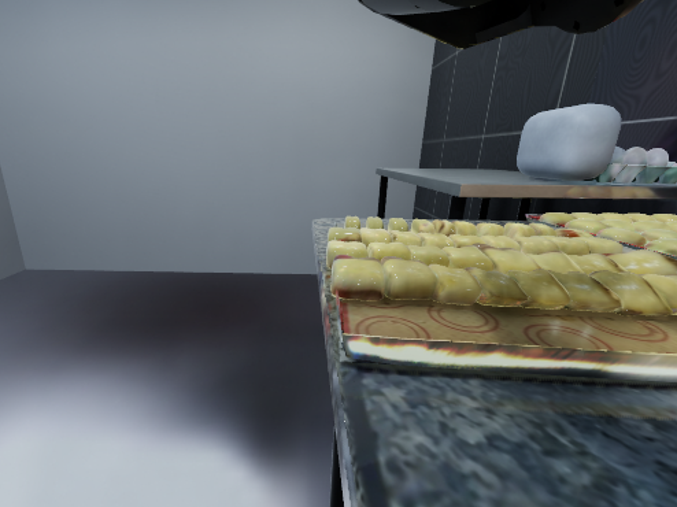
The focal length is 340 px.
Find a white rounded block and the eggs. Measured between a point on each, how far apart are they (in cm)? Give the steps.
White rounded block: at (570, 143), depth ≈ 66.5 cm
Eggs: at (629, 163), depth ≈ 67.7 cm
Gap across the image ≈ 13.4 cm
Depth gap = 67.7 − 66.5 = 1.2 cm
Distance = √(gap across the image² + depth gap²) = √(13.4² + 1.2²) = 13.5 cm
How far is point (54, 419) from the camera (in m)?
1.154
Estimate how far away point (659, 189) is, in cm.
66.8
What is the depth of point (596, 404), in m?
0.164
